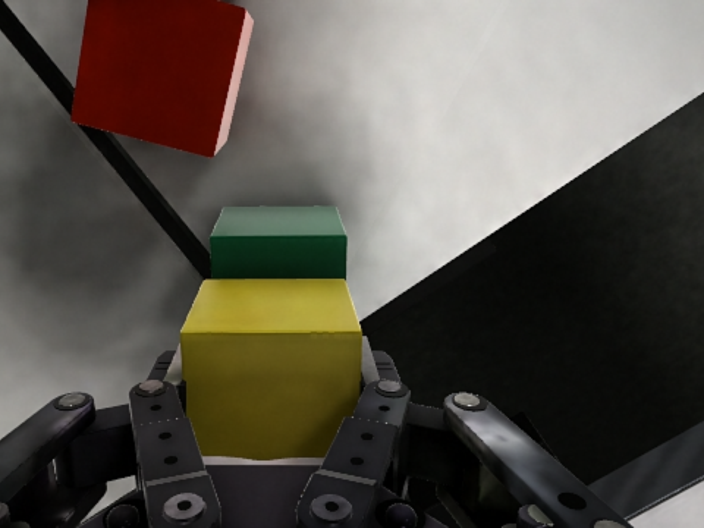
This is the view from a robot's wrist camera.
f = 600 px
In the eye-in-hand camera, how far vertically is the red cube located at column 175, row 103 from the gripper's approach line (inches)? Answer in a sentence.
Jog 3.3 inches up.
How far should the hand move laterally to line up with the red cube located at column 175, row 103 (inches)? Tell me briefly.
1.3 inches to the left, approximately.
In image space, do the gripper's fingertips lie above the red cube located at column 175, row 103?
No.
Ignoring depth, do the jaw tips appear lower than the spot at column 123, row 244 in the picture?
Yes.
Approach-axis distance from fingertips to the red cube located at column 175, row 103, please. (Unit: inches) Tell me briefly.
0.8 inches along the approach axis.
